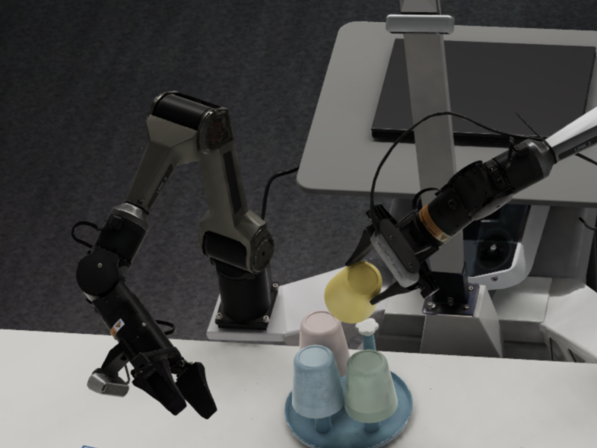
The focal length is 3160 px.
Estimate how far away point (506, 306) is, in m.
4.72
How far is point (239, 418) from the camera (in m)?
4.48
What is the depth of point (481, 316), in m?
4.62
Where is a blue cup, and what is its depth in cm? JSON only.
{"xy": [325, 395], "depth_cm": 436.5}
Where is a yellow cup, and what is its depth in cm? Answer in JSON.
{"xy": [357, 290], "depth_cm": 428.9}
